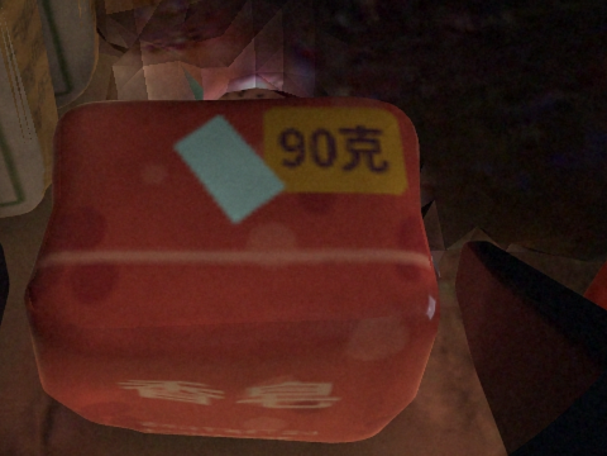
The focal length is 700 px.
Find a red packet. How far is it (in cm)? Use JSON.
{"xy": [167, 331], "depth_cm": 10.2}
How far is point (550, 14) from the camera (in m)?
0.135
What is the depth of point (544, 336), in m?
0.094
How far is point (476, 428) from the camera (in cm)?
15.3
